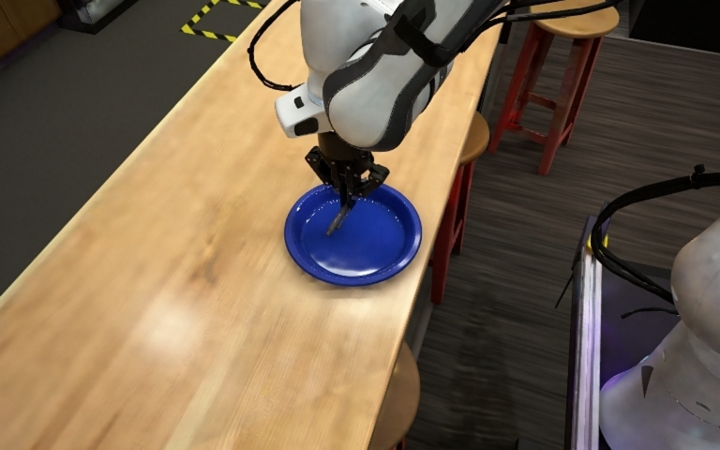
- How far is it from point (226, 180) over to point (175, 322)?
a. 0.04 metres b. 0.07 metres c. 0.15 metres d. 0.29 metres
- d
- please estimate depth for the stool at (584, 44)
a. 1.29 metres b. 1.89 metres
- b
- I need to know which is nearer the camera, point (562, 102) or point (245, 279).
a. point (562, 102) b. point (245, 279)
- b
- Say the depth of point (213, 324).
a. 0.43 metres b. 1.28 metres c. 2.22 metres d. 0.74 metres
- d
